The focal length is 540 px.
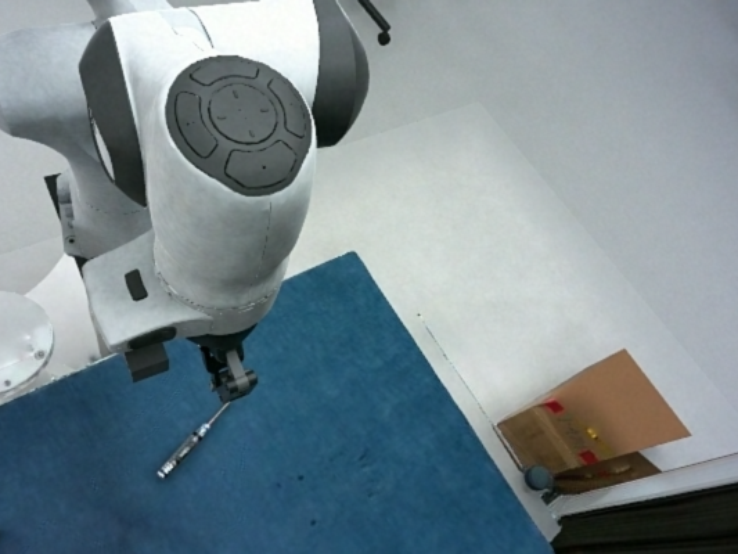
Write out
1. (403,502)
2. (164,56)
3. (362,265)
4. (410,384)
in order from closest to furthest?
(164,56)
(403,502)
(410,384)
(362,265)

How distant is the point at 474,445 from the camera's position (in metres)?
0.900

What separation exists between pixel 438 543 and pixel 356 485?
0.146 metres

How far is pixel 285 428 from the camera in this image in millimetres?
818

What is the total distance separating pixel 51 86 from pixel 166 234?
35.6 centimetres

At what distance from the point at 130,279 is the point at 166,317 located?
0.118 ft

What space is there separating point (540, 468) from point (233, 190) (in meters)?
1.637

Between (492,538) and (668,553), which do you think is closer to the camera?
(492,538)

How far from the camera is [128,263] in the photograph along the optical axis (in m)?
0.351

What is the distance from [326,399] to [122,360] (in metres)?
0.312

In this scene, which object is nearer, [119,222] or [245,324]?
[245,324]

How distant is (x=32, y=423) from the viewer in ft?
2.349

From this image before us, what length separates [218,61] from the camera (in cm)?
25.9

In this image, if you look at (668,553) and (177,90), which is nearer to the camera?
(177,90)

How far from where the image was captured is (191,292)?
329 millimetres

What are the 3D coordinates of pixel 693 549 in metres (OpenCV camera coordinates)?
(0.643, 0.541, 1.111)

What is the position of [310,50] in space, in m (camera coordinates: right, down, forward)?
(-0.036, -0.139, 0.333)

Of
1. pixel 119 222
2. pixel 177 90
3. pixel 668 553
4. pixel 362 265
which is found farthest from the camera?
pixel 668 553

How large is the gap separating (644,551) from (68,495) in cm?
116.9

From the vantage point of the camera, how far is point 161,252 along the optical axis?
0.327 meters

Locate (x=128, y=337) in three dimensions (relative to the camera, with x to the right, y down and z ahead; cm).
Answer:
(-15.1, 3.8, 33.6)

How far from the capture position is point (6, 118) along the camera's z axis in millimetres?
524

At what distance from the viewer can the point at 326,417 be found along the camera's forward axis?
84.5cm
